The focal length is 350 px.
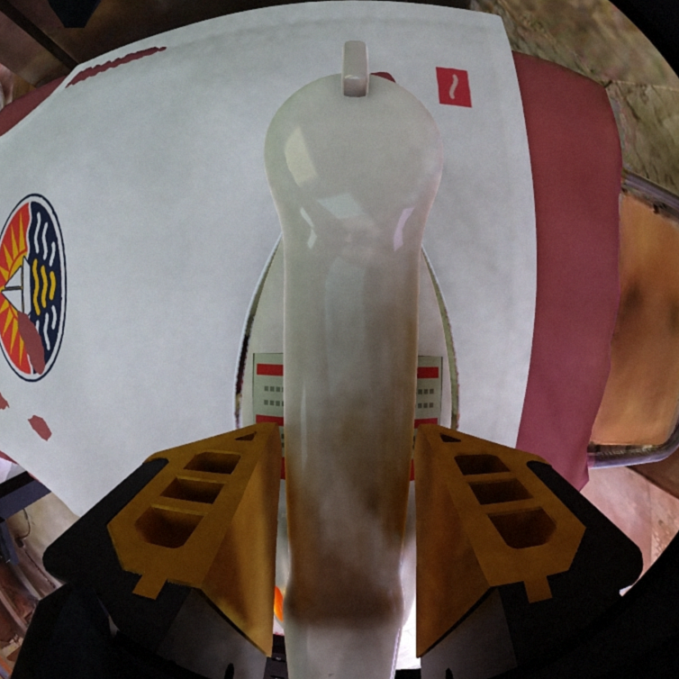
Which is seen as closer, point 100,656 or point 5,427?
point 100,656

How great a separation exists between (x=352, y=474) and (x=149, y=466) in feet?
0.14

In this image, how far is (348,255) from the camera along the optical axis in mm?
71

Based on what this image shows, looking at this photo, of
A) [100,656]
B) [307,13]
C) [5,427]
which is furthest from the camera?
[5,427]

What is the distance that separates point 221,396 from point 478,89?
0.30 metres

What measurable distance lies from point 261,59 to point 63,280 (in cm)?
24.8

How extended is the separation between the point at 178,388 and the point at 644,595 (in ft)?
0.89

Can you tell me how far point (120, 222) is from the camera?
23.2 centimetres

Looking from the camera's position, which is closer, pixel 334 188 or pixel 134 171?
pixel 334 188

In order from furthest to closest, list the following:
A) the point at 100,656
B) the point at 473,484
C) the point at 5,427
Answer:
the point at 5,427
the point at 473,484
the point at 100,656

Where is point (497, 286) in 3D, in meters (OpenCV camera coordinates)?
(0.104, -0.035, 0.215)

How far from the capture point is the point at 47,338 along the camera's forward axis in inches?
9.96

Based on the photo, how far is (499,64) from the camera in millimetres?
198

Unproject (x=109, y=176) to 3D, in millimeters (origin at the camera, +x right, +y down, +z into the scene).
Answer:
(-191, -134, 228)

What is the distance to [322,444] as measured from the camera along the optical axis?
73mm

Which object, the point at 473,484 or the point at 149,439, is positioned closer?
the point at 473,484

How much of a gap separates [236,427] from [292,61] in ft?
0.83

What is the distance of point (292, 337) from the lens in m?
0.07

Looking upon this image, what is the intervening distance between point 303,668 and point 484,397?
203mm

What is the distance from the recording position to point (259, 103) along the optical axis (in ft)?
0.69

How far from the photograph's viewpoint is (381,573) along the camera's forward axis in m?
0.07

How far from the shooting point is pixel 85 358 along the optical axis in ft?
0.82

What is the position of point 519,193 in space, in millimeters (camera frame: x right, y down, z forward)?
(124, -101, 208)
